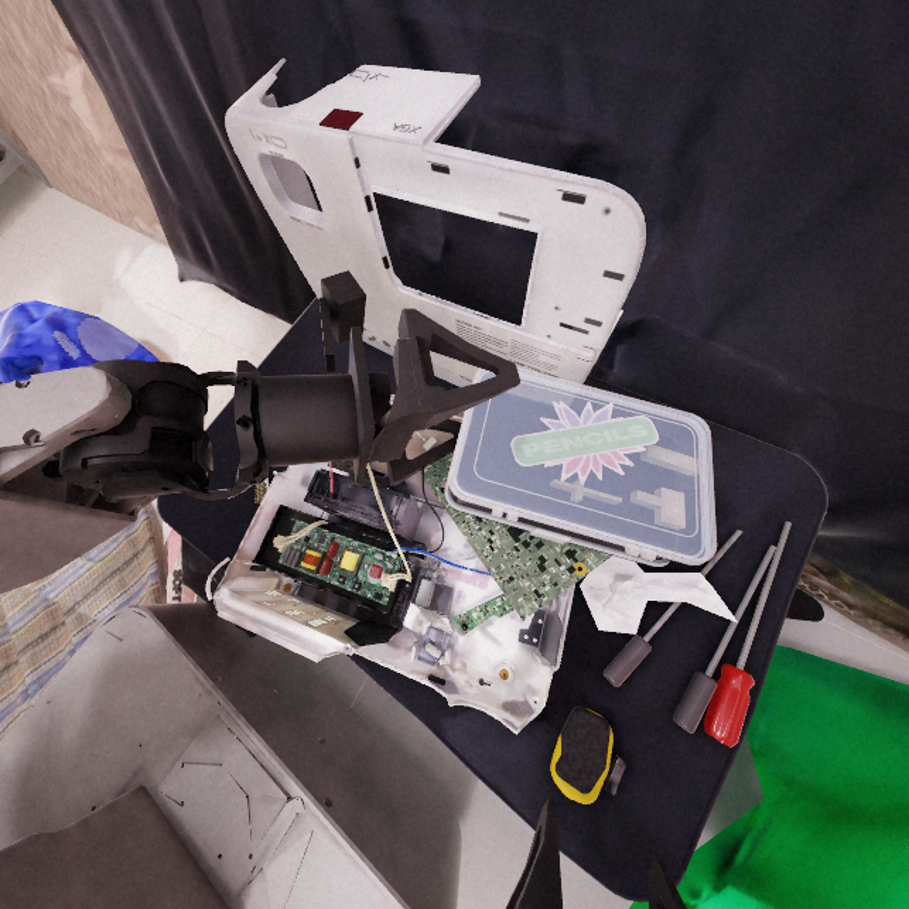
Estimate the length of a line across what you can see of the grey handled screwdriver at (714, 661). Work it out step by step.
True size ≈ 17.8 cm
Opposite edges: (681, 728), (772, 545)
Size in pixels = √((772 - 681)² + (728 - 545)²) = 204 px
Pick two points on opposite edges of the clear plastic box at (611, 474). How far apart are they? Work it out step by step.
True size ≈ 17.0 cm
Opposite edges: (458, 434), (715, 501)
Size in pixels = √((715 - 458)² + (501 - 434)²) = 266 px
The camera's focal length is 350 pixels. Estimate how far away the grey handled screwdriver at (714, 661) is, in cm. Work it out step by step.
Distance = focal length × true size / size in pixels = 350 × 17.8 / 204 = 30.5 cm
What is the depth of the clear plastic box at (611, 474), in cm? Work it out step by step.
Distance = focal length × true size / size in pixels = 350 × 17.0 / 266 = 22.4 cm
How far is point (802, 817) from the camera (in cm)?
35.4
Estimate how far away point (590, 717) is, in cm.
28.3
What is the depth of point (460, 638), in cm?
33.5
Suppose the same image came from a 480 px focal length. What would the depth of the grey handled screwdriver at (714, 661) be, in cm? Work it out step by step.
Distance = focal length × true size / size in pixels = 480 × 17.8 / 204 = 41.9 cm
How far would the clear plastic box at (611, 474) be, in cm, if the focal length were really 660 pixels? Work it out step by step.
Distance = focal length × true size / size in pixels = 660 × 17.0 / 266 = 42.2 cm
